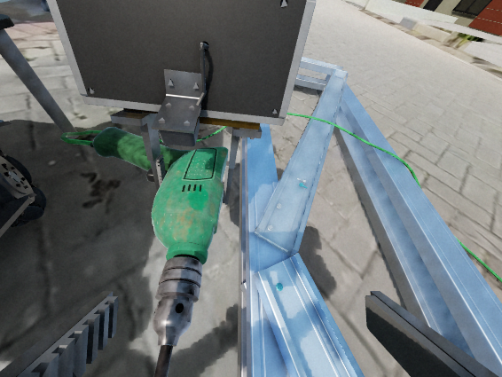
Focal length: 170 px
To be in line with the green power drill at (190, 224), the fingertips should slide forty-one millimetres to the left.
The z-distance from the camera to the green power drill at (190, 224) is one hundred forty-three millimetres.
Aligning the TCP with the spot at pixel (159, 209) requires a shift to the left.
